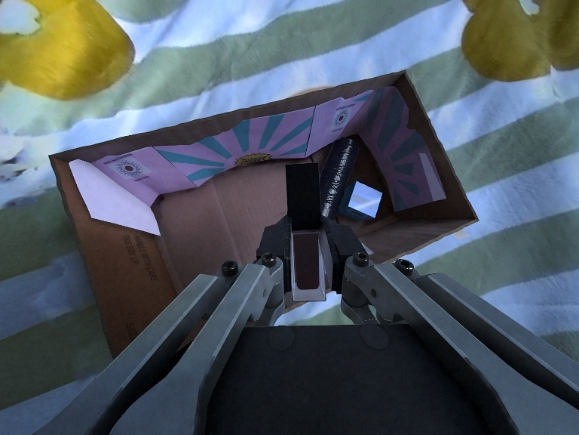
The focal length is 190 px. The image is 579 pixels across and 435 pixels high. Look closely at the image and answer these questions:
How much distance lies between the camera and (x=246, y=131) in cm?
19.1

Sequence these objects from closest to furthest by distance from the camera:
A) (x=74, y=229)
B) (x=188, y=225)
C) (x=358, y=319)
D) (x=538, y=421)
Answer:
(x=538, y=421) → (x=358, y=319) → (x=74, y=229) → (x=188, y=225)

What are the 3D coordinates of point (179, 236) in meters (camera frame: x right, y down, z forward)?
(-0.133, 0.023, 0.225)

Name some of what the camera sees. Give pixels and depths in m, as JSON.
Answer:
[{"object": "small blue carton", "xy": [363, 196], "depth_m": 0.230}]

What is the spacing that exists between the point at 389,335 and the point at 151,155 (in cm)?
21.5

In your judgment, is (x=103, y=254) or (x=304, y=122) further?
(x=304, y=122)

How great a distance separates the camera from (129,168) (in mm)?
176

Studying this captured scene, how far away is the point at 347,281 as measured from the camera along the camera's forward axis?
0.223 ft

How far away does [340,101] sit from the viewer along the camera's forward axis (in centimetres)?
19.1

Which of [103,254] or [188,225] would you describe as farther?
[188,225]

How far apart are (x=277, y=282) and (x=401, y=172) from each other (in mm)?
238

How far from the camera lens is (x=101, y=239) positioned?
15.0 centimetres

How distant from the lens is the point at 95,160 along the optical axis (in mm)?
158

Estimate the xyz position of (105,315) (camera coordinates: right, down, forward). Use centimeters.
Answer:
(-12.7, 6.7, 13.0)

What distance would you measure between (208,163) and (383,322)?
222mm

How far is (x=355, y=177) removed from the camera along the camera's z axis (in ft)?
0.894

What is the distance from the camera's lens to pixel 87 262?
0.433 ft

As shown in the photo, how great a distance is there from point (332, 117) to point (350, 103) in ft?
0.074
